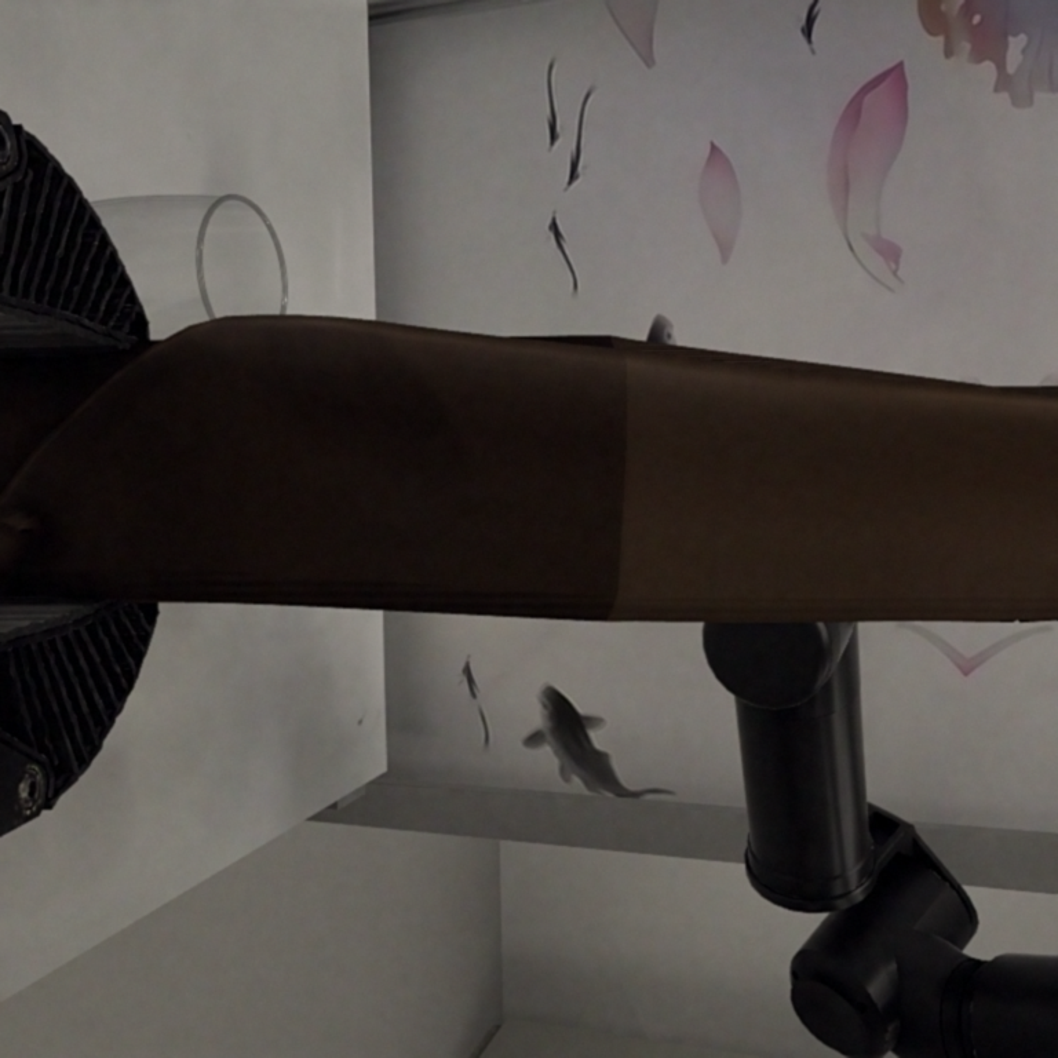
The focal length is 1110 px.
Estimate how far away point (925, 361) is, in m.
0.841
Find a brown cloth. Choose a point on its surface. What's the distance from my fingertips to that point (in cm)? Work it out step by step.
Where the fingertips would meet: pixel (84, 470), depth ≈ 19.2 cm
Brown cloth: pixel (706, 496), depth ≈ 15.8 cm
Ahead = object depth - fingertip depth = 15.8 - 19.2 = -3.4 cm
Right of the fingertips ≈ 10.2 cm
Down from the fingertips ≈ 0.6 cm
Straight-line distance = √(ahead² + right² + down²) = √((-3.4)² + 10.2² + 0.6²) = 10.8 cm
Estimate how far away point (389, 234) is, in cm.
97.8
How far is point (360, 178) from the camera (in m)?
0.922
